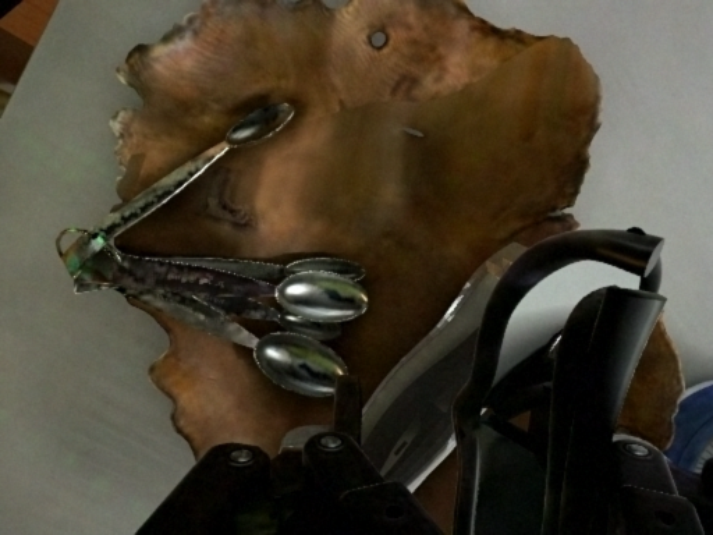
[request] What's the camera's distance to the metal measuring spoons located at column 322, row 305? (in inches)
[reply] approximately 11.0 in
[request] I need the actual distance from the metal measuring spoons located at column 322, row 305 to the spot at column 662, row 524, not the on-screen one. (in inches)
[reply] approximately 8.0 in
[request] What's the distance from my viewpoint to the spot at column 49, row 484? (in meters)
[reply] approximately 0.303 m
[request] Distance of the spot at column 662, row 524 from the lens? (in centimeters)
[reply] approximately 8.8 cm
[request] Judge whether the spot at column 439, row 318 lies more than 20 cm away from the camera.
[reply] yes
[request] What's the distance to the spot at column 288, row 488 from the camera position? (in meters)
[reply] approximately 0.110 m
